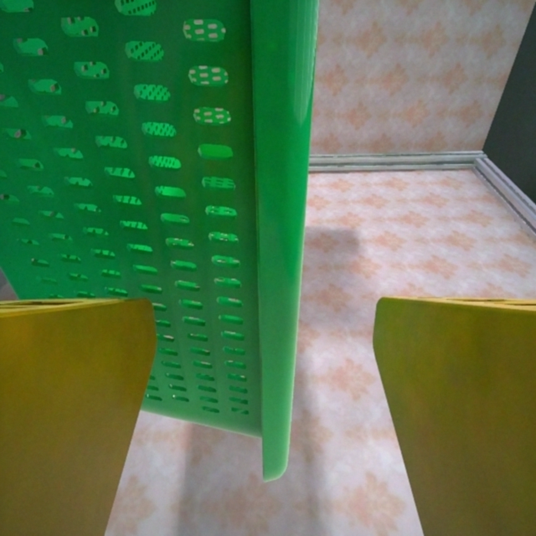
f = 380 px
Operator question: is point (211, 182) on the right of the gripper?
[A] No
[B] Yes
[A]
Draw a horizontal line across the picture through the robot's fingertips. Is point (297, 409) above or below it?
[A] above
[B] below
[B]
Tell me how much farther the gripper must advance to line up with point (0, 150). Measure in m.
0.011 m.
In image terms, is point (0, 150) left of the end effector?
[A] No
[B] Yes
[B]
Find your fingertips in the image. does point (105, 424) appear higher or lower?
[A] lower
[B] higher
[A]
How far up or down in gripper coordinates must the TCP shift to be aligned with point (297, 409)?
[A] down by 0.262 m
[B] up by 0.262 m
[A]
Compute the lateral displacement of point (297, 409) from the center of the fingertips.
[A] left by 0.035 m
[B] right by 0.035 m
[B]
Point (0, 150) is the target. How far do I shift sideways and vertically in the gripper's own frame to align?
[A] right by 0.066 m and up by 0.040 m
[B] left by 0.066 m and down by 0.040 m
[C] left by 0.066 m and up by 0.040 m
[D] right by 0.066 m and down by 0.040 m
[C]
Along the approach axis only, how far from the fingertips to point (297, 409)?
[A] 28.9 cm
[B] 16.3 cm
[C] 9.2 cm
[A]
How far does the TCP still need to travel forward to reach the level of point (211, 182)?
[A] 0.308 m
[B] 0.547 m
[A]
